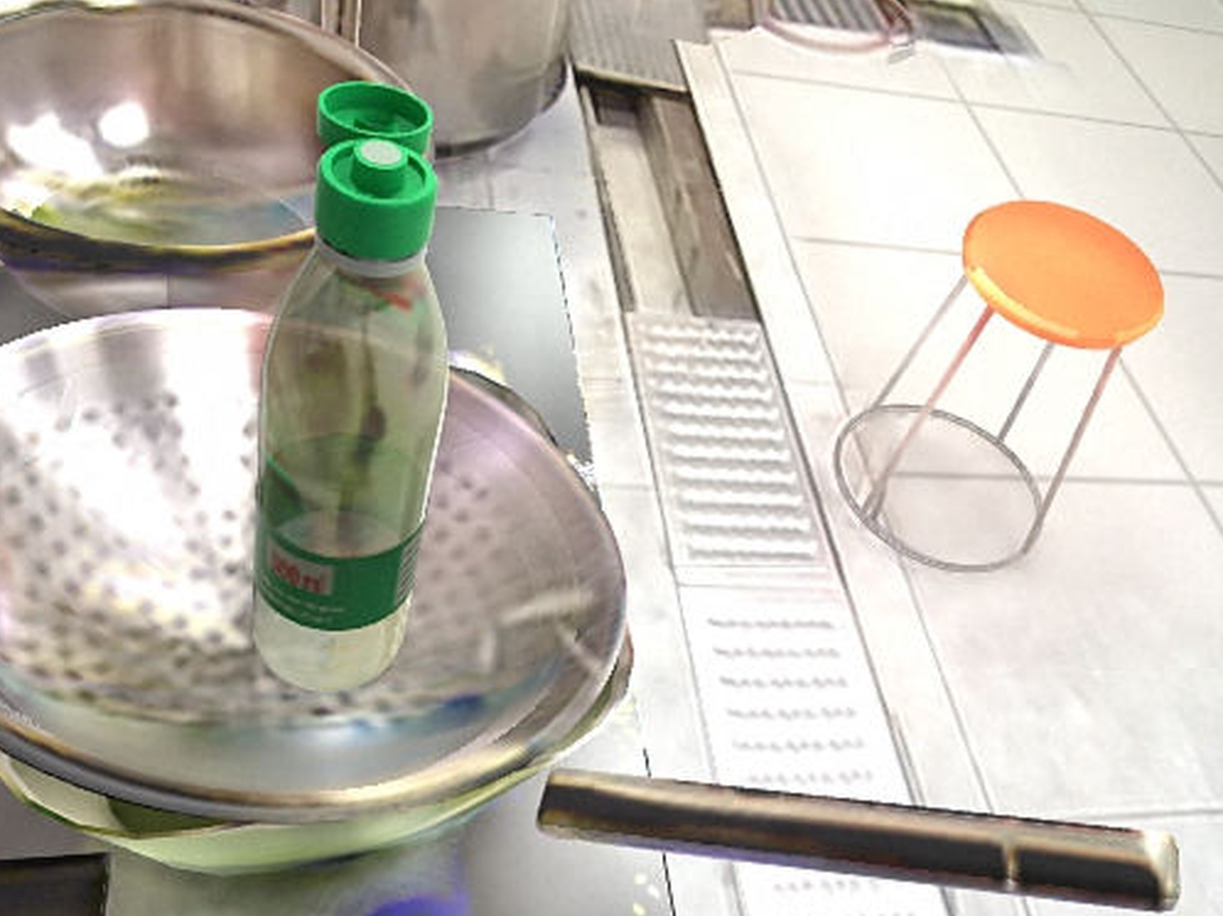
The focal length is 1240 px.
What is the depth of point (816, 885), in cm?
142.5
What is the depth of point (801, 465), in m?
1.912
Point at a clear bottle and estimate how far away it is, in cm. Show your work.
Location: (367, 509)
Edges: (260, 381), (446, 393)
Size in the image = sqrt((446 - 260)^2 + (393 - 381)^2) = 186 px
True size: about 5.8 cm
Depth = focal length * true size / size in the image = 1240 * 5.8 / 186 = 38.7 cm
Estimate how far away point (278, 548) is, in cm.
44.2
